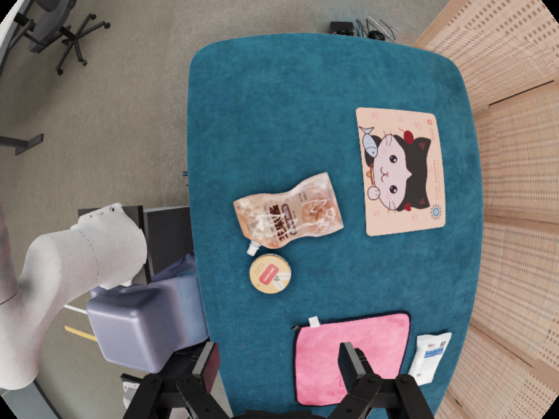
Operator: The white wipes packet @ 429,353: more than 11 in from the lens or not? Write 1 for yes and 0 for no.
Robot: 1
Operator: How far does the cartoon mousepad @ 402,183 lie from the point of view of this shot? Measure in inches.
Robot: 16.6
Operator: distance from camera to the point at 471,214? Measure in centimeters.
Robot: 42.8
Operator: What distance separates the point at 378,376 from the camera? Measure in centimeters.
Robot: 9.6
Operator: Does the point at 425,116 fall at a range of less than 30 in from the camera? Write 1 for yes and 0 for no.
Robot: 1
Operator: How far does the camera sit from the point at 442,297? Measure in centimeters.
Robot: 44.0
